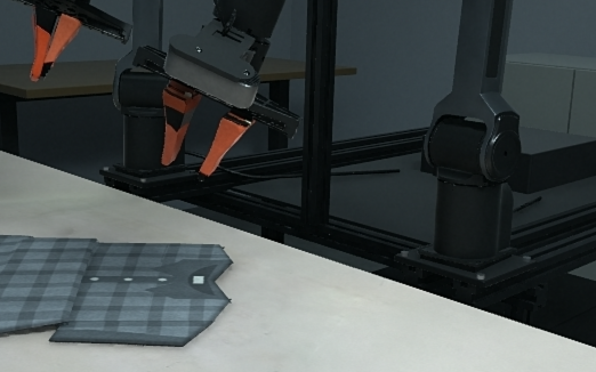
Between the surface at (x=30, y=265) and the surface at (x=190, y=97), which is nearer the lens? surface at (x=190, y=97)
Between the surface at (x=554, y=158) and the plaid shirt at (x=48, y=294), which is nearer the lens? plaid shirt at (x=48, y=294)
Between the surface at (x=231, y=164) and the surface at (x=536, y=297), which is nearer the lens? surface at (x=536, y=297)
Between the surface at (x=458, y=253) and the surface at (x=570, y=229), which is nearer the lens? surface at (x=458, y=253)
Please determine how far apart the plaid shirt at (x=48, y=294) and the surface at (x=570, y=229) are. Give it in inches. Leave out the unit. 29.1
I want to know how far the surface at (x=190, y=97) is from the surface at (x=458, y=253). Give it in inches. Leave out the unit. 14.1
